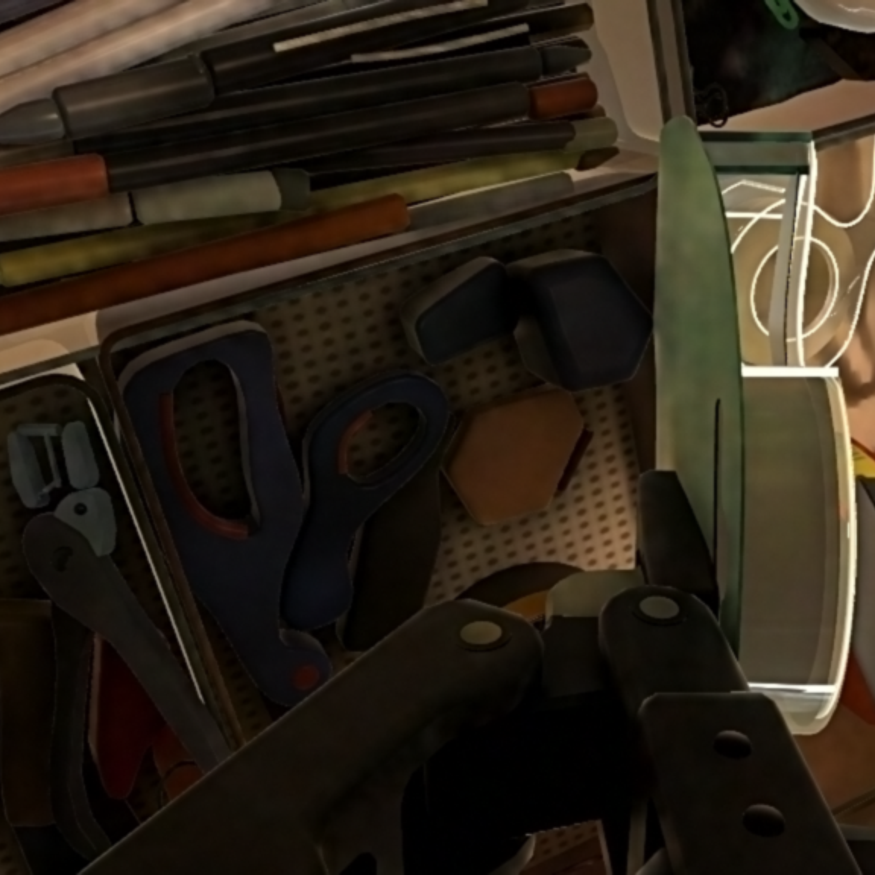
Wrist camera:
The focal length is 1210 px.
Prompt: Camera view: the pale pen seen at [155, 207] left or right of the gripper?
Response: left

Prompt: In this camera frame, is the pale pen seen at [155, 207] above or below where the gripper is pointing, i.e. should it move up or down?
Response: up

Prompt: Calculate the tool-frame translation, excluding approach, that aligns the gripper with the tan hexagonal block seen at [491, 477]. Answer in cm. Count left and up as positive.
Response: [4.7, -7.1]

